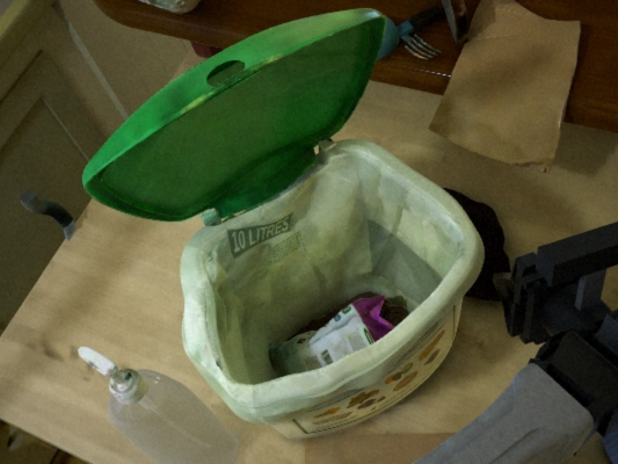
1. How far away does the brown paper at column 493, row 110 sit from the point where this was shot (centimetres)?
87.2 centimeters
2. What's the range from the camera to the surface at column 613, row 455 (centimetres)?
79.5 centimeters
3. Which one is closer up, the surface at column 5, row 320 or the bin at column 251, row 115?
the bin at column 251, row 115
